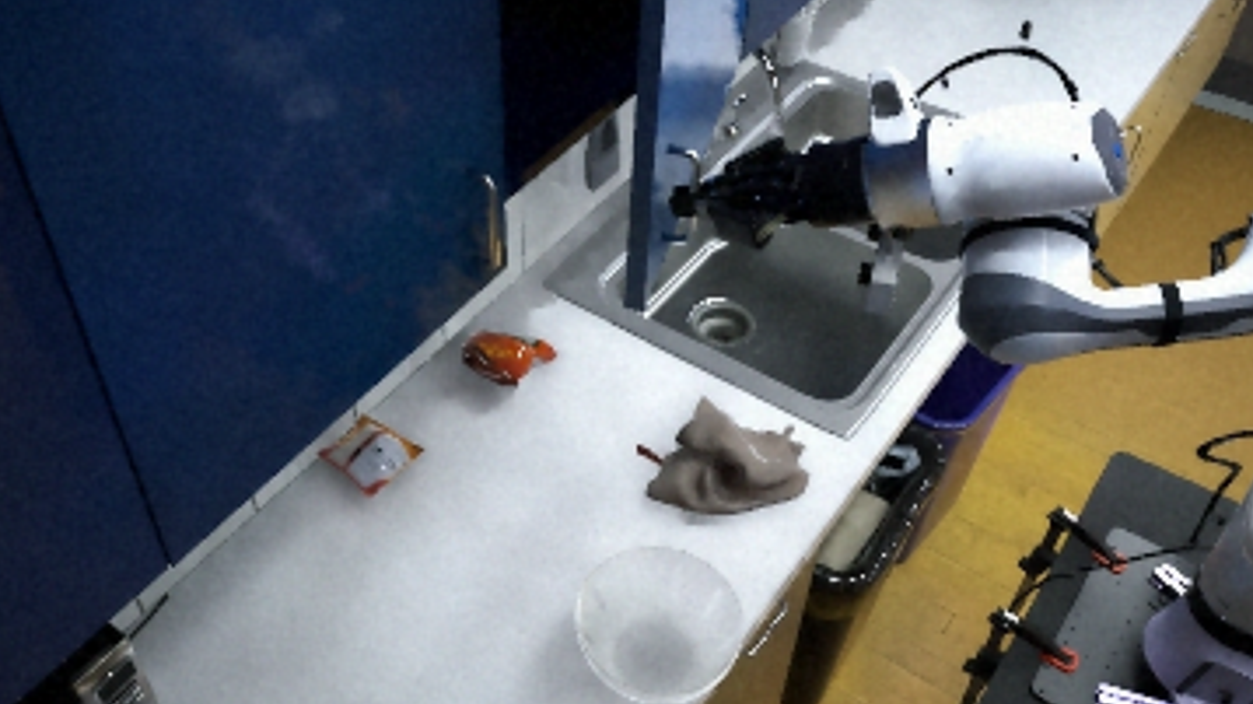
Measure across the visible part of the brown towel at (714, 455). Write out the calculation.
Real size ≈ 22.9 cm
Edge pixels: (637, 455), (801, 455)
Apparent size = 801 - 637 = 164 px
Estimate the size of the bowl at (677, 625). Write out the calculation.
Real size ≈ 19.5 cm
Edge pixels: (600, 564), (718, 682)
Apparent size = √((718 - 600)² + (682 - 564)²) = 167 px
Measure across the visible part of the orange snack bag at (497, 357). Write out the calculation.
Real size ≈ 11.5 cm
Edge pixels: (462, 351), (538, 365)
Apparent size = √((538 - 462)² + (365 - 351)²) = 77 px
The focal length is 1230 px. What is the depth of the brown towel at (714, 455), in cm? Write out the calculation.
Depth = focal length × real size / apparent size = 1230 × 22.9 / 164 = 171.8 cm
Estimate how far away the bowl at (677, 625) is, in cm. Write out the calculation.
Depth = focal length × real size / apparent size = 1230 × 19.5 / 167 = 143.6 cm
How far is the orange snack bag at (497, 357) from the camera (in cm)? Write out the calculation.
Depth = focal length × real size / apparent size = 1230 × 11.5 / 77 = 183.7 cm
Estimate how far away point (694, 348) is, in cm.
188.9
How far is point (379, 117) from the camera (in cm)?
93.8
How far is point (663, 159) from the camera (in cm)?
106.8
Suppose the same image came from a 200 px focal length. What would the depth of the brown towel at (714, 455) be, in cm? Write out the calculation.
Depth = focal length × real size / apparent size = 200 × 22.9 / 164 = 27.9 cm
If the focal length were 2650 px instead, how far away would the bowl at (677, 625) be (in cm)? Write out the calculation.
Depth = focal length × real size / apparent size = 2650 × 19.5 / 167 = 309.4 cm
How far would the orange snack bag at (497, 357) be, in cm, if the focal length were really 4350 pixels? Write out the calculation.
Depth = focal length × real size / apparent size = 4350 × 11.5 / 77 = 649.7 cm
